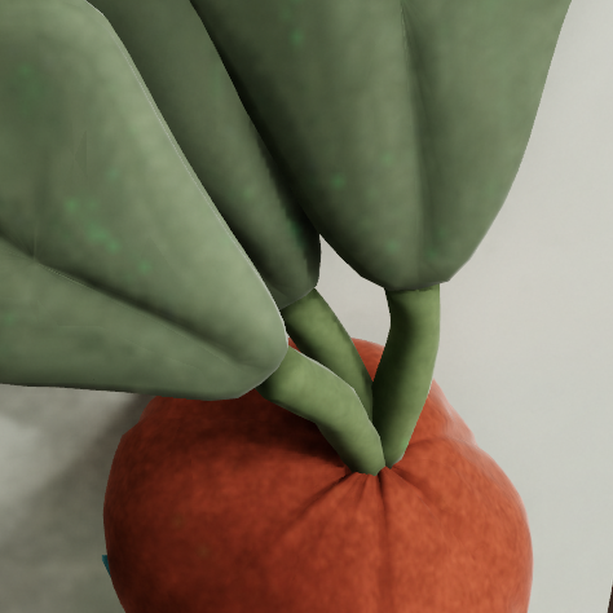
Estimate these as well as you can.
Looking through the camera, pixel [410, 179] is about 15.2 cm away.
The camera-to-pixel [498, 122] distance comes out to 14.9 cm.
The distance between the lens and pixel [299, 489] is 18.3 cm.
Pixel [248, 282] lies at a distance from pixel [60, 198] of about 2.7 cm.
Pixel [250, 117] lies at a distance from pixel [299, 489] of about 6.4 cm.
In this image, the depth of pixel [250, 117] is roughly 14.7 cm.
